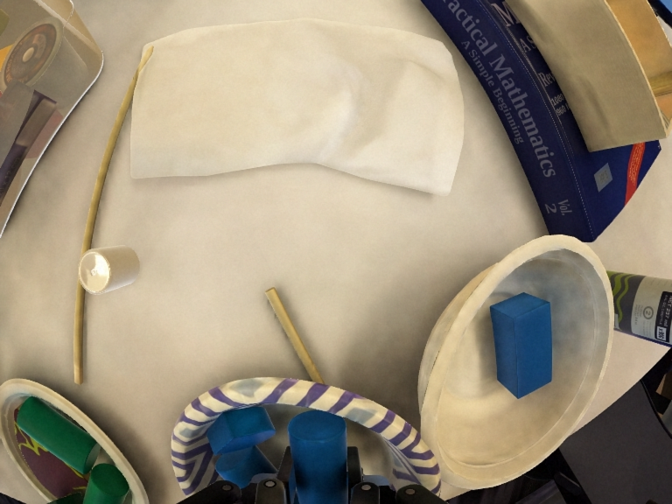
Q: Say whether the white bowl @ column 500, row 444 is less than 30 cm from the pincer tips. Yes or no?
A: Yes
